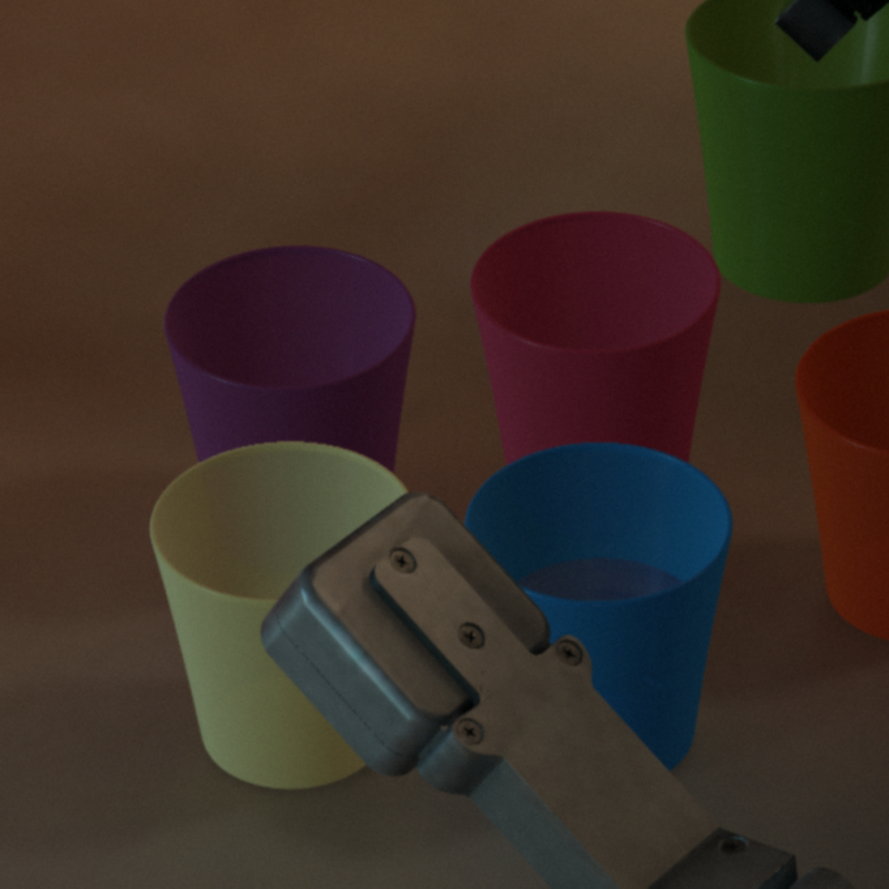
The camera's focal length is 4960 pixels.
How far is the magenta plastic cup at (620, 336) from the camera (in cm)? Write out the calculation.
Real span: about 7.1 cm
Edge pixels: (481, 339), (709, 335)
Span in pixels = sqrt((709 - 481)^2 + (339 - 335)^2) = 228 px
Depth = focal length * real span / span in pixels = 4960 * 7.1 / 228 = 154.5 cm
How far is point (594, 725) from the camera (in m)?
0.971
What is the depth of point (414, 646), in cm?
96.7
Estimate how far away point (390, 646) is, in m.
0.965
